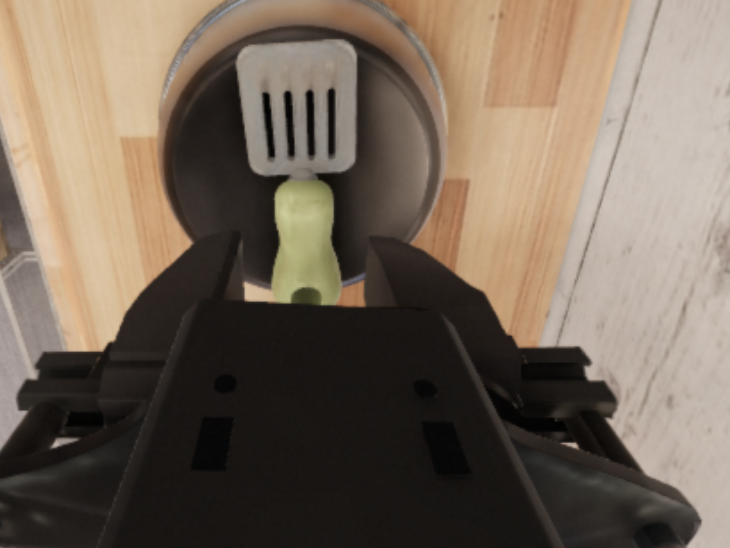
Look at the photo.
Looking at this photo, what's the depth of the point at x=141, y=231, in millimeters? 198
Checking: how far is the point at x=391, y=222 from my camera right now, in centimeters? 15.5
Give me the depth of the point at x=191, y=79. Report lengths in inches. 4.9
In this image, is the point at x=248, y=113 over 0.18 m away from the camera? no
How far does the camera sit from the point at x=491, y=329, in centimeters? 8.2
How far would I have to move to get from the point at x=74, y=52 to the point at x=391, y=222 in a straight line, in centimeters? 14.0
